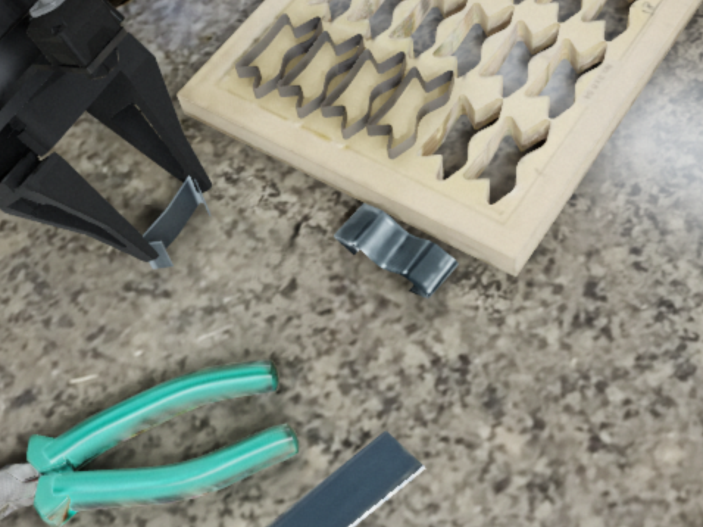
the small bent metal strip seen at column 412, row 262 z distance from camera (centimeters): 50.1
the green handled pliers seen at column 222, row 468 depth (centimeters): 45.2
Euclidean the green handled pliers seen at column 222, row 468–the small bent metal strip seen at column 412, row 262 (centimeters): 13.4
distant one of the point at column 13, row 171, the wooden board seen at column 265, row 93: wooden board seen at column 265, row 93
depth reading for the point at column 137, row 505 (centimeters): 45.9
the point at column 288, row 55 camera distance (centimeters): 56.9
